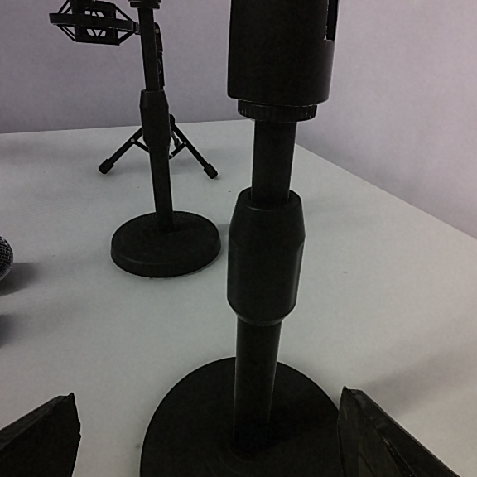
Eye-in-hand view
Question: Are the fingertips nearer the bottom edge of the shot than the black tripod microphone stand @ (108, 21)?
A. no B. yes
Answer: B.

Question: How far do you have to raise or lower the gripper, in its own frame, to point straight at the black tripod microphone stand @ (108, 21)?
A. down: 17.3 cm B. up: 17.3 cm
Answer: B.

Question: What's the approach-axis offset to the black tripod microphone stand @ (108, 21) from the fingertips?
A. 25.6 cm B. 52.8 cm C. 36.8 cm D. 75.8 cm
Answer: C.

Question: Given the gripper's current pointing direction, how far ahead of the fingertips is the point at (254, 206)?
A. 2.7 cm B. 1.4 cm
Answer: A.

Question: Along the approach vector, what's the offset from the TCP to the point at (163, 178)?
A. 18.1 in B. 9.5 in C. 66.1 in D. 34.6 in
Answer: B.

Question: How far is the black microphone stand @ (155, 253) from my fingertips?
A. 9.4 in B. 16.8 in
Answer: A.

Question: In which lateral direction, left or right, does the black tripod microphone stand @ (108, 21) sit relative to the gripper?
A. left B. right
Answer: A.

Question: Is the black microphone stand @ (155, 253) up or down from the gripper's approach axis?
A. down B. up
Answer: A.

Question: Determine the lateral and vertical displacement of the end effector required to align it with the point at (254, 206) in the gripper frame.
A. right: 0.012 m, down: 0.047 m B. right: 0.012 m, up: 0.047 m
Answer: B.

